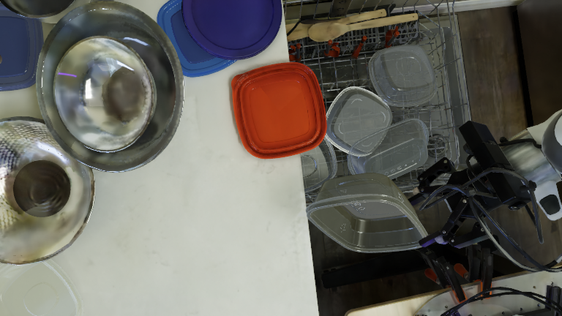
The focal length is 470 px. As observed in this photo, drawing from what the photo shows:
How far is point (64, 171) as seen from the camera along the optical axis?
2.933 feet

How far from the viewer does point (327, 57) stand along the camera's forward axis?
1.29 meters

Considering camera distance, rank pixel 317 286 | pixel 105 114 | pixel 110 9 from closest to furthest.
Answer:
pixel 110 9 < pixel 105 114 < pixel 317 286

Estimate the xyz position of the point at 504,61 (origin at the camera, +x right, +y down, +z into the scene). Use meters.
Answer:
(0.877, -0.378, 1.836)

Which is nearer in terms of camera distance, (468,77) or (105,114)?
(105,114)

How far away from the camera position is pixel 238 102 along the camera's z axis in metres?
0.90

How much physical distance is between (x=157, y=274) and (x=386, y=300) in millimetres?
1171

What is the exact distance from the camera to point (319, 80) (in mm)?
1671

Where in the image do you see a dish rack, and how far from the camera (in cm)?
(328,95), 132.7 cm

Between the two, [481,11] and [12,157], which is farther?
[481,11]

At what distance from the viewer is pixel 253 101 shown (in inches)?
35.38

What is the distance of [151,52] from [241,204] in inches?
12.79

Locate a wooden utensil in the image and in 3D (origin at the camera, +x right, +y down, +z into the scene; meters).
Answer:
(319, 33), at (0.105, -0.341, 1.277)

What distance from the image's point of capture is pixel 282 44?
0.91m

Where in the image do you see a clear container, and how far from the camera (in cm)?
(378, 222), 83.9 cm

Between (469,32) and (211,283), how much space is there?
1476 mm

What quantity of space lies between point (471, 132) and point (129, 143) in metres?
0.54

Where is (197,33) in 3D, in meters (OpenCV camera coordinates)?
(-0.156, -0.232, 0.870)

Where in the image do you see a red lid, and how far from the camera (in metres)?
(288, 105), 0.899 metres

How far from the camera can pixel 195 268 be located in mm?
896

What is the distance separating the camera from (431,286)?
5.965ft
